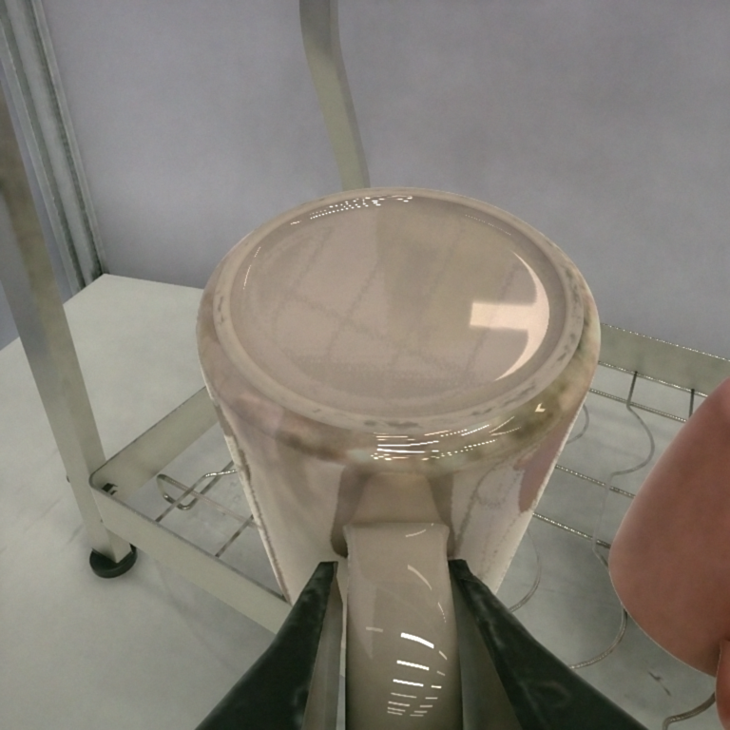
Prompt: If you measured from the camera, how much farther would the spot at pixel 100,115 be than the spot at pixel 53,724? Use centimeters. Leave out the unit.
Response: 29.3

Prompt: Based on this photo, what's the distance between the pale pink mug at pixel 411,371 and the silver dish rack at pixel 67,395? Use centimeters. Leave out the unit.
Response: 18.0

Prompt: Can you tell how far the silver dish rack at pixel 67,395 is from the camera? Use centimeters. Leave out the unit.
Response: 22.6

Prompt: I want the one farther from the camera, the pale pink mug at pixel 411,371 or the spot at pixel 183,393.
Response: spot at pixel 183,393

Prompt: Can you tell how much farther the camera is from the spot at pixel 153,533 than from the spot at pixel 220,276? Use centimeters. Leave out the unit.
Response: 11.9

Prompt: distance from camera to the spot at pixel 458,689? Use centimeters. Leave out the unit.
Response: 8.5

Prompt: How far away does the spot at pixel 325,498 sit from the point where this was shot? Use centimeters. Leave out the unit.
Response: 10.1

